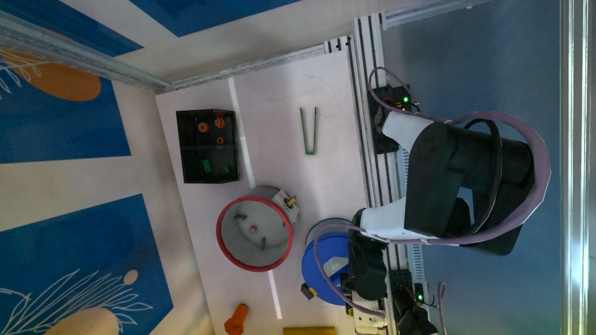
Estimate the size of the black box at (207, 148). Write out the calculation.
Actual size ~ 24.1 cm
Edges: (205, 109), (210, 183)
Apparent size = sqrt((210 - 205)**2 + (183 - 109)**2) = 74 px
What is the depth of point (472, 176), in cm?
17.4
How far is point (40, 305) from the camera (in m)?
0.347
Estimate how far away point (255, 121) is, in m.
0.609
